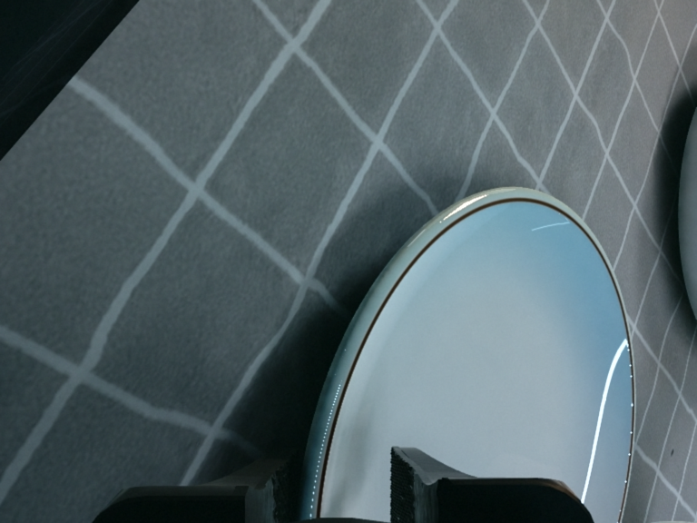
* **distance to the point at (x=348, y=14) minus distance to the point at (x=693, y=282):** -0.145 m
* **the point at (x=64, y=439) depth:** 0.123 m
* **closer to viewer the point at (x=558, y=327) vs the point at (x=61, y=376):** The point at (x=61, y=376)
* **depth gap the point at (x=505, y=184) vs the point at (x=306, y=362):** 0.061 m
